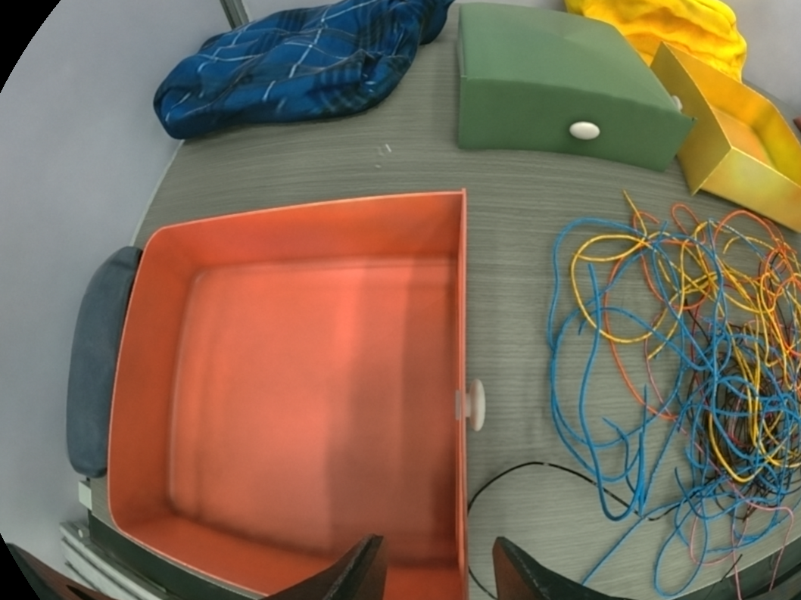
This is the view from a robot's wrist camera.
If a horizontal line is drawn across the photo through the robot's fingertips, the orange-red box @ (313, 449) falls above it.
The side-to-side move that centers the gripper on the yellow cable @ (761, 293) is 21cm right.
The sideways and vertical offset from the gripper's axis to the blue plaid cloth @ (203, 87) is 24cm left and 24cm up.
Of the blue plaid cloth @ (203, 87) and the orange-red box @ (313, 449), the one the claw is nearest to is the orange-red box.
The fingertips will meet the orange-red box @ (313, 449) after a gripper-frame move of 7cm left, 3cm down and 7cm forward.
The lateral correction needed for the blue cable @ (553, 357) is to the right.
